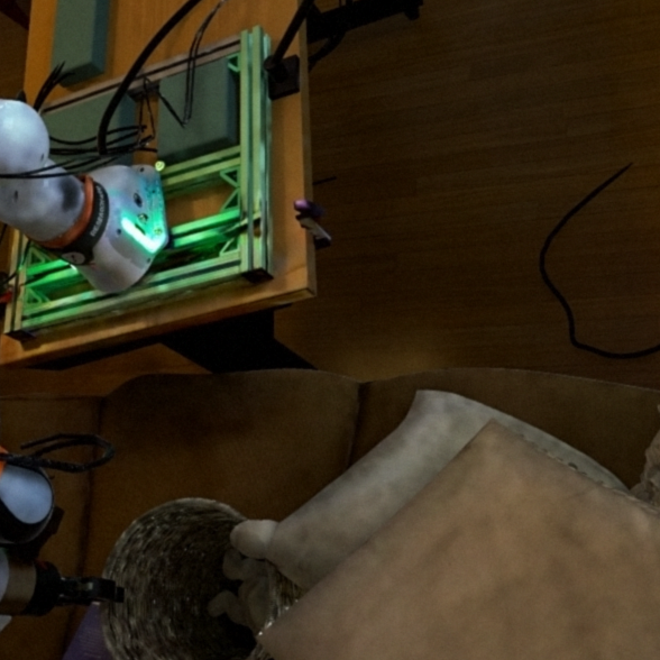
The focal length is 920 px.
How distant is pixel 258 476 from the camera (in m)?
1.61

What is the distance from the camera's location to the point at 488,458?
1.10m

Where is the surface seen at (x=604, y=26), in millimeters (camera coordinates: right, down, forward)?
(643, -710, 2177)

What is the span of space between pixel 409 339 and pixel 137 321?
0.78m

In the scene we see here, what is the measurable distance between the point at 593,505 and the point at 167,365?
5.191ft

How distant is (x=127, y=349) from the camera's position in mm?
1599

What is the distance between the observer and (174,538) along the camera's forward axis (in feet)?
4.68

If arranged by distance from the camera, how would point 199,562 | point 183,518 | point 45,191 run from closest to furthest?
point 45,191, point 183,518, point 199,562

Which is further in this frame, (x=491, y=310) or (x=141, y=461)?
(x=491, y=310)

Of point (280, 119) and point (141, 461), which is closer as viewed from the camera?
point (280, 119)

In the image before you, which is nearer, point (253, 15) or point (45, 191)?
point (45, 191)

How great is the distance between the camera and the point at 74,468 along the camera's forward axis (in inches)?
43.82

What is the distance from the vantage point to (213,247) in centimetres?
147.0

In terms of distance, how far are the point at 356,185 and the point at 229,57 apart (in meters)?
0.80

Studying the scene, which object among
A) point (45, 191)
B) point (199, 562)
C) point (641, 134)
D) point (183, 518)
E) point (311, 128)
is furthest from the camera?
point (311, 128)

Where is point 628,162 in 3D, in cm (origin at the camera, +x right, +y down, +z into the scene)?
(65.4, -36.8, 202.6)

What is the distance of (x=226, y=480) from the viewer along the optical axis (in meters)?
1.63

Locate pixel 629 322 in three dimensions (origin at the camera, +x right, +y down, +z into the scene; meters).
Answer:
(0.619, -0.015, 1.895)

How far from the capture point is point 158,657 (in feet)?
4.48

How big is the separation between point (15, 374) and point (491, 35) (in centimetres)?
158.4

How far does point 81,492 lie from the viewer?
178.3 centimetres

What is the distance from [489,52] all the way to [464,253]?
542 millimetres

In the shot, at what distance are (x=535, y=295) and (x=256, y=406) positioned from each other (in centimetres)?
71.2
